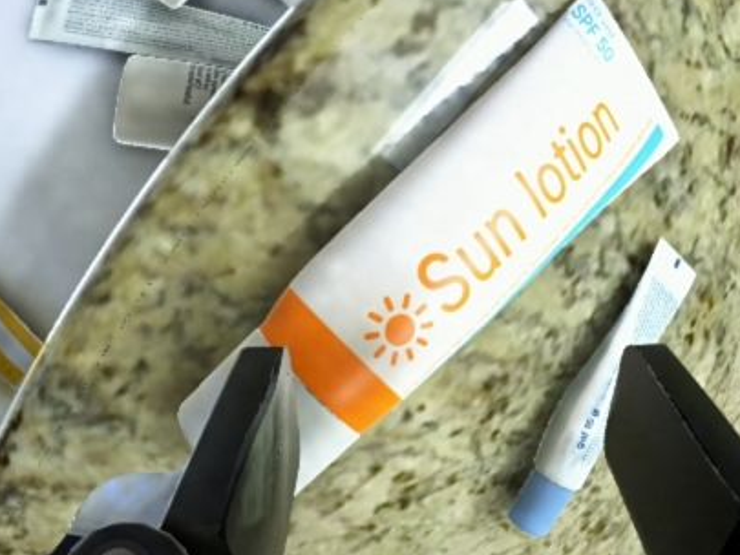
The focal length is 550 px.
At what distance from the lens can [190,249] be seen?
4.86 inches

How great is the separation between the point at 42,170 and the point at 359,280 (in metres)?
0.180

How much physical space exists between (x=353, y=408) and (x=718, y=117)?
6.47 inches

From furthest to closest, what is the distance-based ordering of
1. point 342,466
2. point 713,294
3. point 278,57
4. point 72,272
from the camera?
1. point 72,272
2. point 713,294
3. point 342,466
4. point 278,57

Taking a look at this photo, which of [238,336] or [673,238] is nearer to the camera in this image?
[238,336]

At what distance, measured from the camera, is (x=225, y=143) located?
0.120 m

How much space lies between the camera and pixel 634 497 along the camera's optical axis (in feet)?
0.225

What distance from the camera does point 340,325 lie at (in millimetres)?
111

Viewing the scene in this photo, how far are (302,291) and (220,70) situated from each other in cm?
12.8

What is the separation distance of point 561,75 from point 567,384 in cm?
10.4

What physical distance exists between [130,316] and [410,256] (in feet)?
0.221

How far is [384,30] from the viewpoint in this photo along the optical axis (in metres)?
0.122

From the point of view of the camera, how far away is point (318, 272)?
0.116 metres

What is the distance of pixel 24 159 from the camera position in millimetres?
208

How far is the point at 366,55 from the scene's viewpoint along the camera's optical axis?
123mm

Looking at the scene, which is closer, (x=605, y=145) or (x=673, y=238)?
(x=605, y=145)

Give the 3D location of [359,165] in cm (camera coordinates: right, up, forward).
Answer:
(-0.3, 2.7, 13.1)

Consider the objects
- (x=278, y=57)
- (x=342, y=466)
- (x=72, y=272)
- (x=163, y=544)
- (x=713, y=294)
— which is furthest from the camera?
(x=72, y=272)

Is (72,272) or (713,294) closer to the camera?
(713,294)

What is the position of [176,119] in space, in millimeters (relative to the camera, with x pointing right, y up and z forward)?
(-73, 59, 194)

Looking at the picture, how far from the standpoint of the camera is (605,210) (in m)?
0.161

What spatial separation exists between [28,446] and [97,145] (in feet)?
0.465

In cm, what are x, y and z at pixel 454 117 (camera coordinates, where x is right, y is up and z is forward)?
(2.1, 4.0, 13.5)
